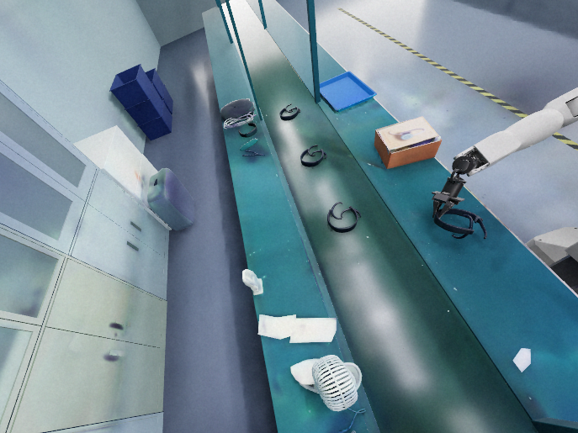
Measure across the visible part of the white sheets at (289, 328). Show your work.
Real size ≈ 32.3 cm
Endpoints: (258, 328), (336, 328)
Size in pixels = 336 - 258 = 78 px
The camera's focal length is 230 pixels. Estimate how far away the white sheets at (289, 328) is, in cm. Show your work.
Depth = focal length · real size / size in pixels = 230 · 32.3 / 78 = 95.2 cm
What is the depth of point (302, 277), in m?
1.041
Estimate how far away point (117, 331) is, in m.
1.462
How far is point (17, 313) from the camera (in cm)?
100.9
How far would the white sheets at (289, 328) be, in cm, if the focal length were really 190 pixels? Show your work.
Depth = focal length · real size / size in pixels = 190 · 32.3 / 78 = 78.7 cm
